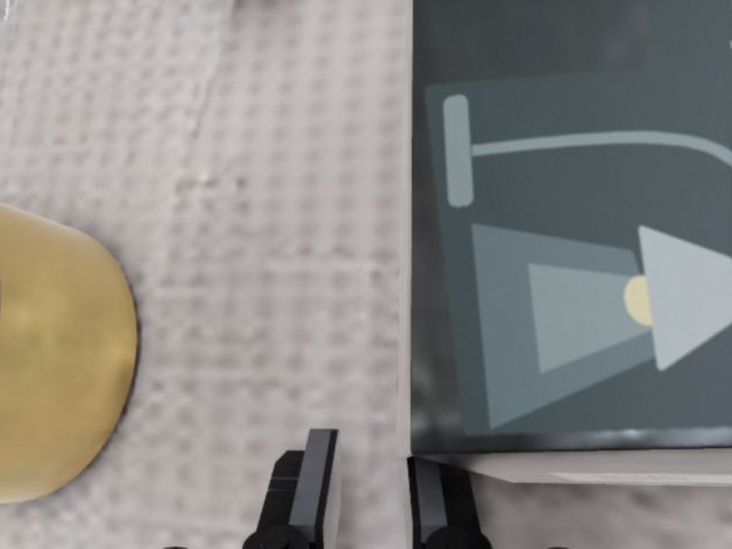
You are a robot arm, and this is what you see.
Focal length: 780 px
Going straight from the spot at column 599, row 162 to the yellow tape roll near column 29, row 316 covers 147 mm.
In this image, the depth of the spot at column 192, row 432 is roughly 229 mm.
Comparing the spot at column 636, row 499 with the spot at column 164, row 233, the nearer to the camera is the spot at column 636, row 499.
